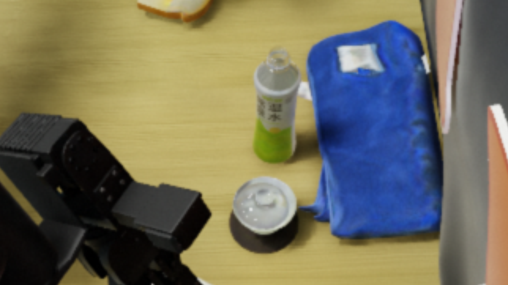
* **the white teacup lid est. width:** 2.9 inches
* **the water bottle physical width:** 2.2 inches
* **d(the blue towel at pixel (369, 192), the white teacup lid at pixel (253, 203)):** 6.7 inches
